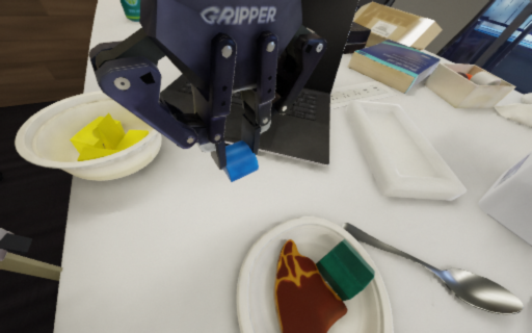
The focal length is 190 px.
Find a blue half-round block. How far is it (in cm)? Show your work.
Position in the image: (237, 154)
Edge pixels: (231, 144), (245, 175)
Span in the image = √((245 − 231)² + (175 − 144)²) = 34 px
Real span ≈ 3.2 cm
Depth = focal length × real span / span in the image = 190 × 3.2 / 34 = 17.9 cm
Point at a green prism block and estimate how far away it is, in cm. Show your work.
Position in the image: (337, 269)
Edge pixels: (330, 284), (361, 257)
Span in the image = √((361 − 330)² + (284 − 257)²) = 41 px
Real span ≈ 4.2 cm
Depth = focal length × real span / span in the image = 190 × 4.2 / 41 = 19.5 cm
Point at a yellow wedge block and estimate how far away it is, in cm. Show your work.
Position in the image: (107, 135)
Edge pixels: (101, 120), (116, 146)
Span in the image = √((116 − 101)² + (146 − 120)²) = 30 px
Real span ≈ 4.1 cm
Depth = focal length × real span / span in the image = 190 × 4.1 / 30 = 26.0 cm
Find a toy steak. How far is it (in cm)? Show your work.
Position in the image: (319, 305)
Edge pixels: (275, 309), (320, 276)
Span in the image = √((320 − 275)² + (309 − 276)²) = 56 px
Real span ≈ 5.5 cm
Depth = focal length × real span / span in the image = 190 × 5.5 / 56 = 18.7 cm
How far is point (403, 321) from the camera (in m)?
0.189
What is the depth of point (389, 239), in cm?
24.2
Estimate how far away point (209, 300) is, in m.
0.184
